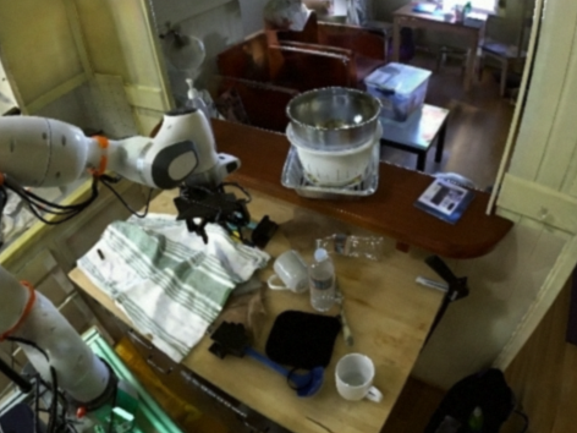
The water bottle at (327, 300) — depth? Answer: 98.6cm
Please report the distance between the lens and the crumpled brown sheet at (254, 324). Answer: 99.0cm
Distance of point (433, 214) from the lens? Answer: 102.4cm
